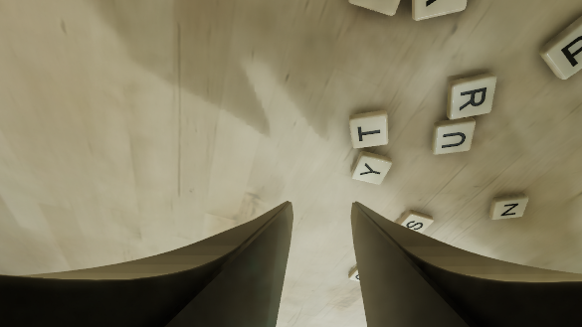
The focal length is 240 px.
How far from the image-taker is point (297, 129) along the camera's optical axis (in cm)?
13.2

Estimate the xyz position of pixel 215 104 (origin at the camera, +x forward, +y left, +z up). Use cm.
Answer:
(13.0, 3.7, 3.1)

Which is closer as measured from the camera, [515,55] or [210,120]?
[515,55]

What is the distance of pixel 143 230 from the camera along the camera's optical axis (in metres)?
0.216

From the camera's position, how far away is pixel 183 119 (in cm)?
13.9

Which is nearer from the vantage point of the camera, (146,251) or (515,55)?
(515,55)

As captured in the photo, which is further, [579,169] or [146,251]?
[146,251]

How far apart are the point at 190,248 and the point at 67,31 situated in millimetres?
126

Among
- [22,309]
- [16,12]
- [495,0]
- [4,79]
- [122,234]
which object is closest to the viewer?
[22,309]

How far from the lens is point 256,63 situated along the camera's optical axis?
11.2 centimetres

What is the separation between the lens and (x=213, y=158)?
155 mm

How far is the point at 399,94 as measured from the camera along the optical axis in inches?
4.33

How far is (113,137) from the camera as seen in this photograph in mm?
155

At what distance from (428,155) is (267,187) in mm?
102

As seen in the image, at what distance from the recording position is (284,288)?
25.7 cm

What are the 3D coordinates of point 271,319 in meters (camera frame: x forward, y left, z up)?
(0.079, 0.005, -0.048)

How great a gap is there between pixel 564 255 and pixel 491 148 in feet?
0.471

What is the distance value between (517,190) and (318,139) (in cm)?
13.0

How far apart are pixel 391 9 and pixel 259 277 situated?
0.101 metres

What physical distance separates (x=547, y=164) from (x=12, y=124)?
30.6 centimetres

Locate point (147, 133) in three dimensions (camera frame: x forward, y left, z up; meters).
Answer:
(0.149, 0.079, 0.018)

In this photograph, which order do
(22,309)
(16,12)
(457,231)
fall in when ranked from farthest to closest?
(457,231) > (16,12) > (22,309)

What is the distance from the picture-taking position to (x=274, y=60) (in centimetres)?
11.0
